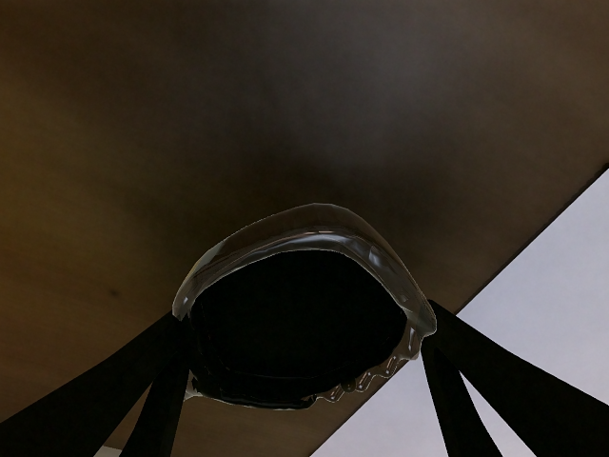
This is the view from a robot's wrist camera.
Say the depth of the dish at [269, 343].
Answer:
It's about 11 cm away.
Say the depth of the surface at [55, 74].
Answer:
It's about 11 cm away.
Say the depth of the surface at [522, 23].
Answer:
It's about 10 cm away.
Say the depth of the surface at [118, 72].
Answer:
It's about 11 cm away.
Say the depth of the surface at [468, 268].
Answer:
It's about 15 cm away.
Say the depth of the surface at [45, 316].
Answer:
It's about 16 cm away.
